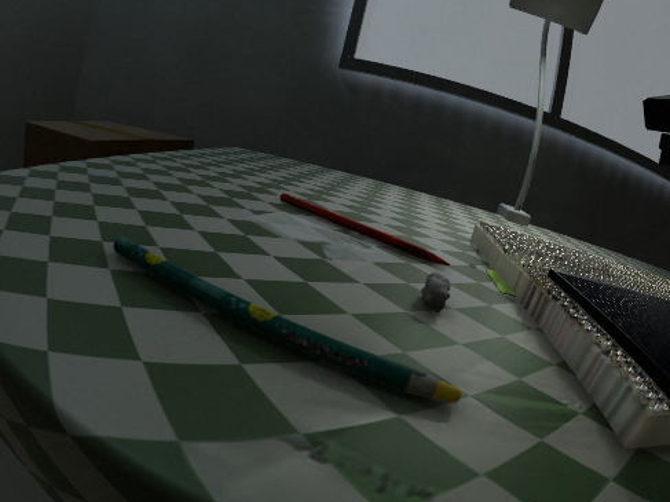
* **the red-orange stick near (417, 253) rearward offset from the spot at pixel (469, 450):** 0.167m.
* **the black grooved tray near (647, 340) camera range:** 0.117m.
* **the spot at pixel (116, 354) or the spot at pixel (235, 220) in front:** The spot at pixel (116, 354).
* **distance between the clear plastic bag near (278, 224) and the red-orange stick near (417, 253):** 0.107m.
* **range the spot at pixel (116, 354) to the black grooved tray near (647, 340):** 0.226m.
